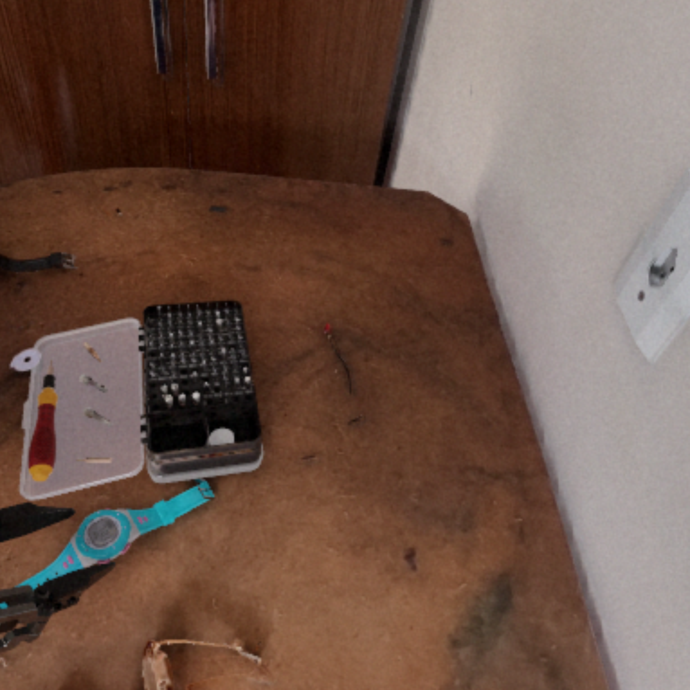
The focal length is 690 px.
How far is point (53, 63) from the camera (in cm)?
118.4
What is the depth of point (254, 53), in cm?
121.1
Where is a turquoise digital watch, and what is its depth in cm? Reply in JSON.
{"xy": [99, 528], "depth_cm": 52.3}
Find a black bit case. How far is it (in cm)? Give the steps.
Position in the image: (193, 355)
Opposite edges: (23, 411), (253, 381)
Apparent size = sqrt((253 - 23)^2 + (411 - 381)^2) = 232 px
True size ≈ 19.8 cm
Distance from the camera = focal length * true size / apparent size = 690 * 19.8 / 232 = 58.9 cm
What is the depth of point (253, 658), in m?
0.487
